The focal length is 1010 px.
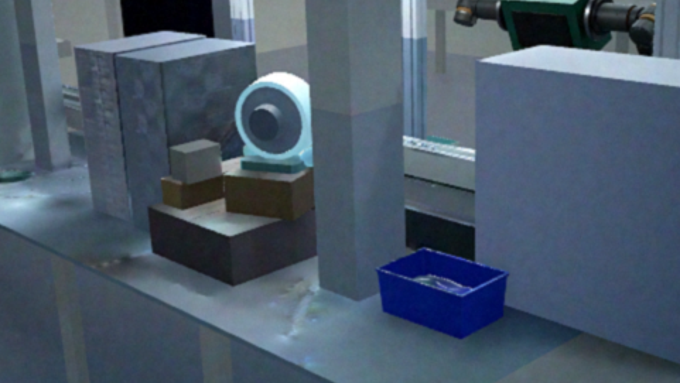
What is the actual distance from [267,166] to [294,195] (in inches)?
5.07

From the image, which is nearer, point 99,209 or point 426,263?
point 426,263

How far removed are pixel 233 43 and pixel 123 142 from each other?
44.9cm

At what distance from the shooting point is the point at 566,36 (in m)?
3.58

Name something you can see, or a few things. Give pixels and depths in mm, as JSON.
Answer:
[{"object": "small grey box", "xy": [197, 153], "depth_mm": 2762}, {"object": "carton", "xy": [249, 191], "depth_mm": 2696}, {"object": "blue crate", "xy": [400, 303], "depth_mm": 2366}, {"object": "large box", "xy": [197, 239], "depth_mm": 2676}]

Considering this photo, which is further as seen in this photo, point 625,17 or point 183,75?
point 625,17

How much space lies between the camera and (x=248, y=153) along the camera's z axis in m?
2.80

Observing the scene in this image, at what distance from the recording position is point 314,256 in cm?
278.5

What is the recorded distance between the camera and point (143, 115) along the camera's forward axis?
290.0cm

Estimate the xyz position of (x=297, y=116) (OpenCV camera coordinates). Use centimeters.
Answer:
(-11.3, -19.9, 268.5)

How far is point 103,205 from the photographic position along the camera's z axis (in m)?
3.22

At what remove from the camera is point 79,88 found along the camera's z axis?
314.3 cm

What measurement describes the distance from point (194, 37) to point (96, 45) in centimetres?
30.4

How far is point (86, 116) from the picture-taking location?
10.352ft

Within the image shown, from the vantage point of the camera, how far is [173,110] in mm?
2845

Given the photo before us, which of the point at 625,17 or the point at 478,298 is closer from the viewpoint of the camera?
the point at 478,298

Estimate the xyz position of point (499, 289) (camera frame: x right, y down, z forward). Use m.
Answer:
(0.367, 0.224, 2.325)

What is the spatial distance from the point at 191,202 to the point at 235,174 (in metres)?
0.17
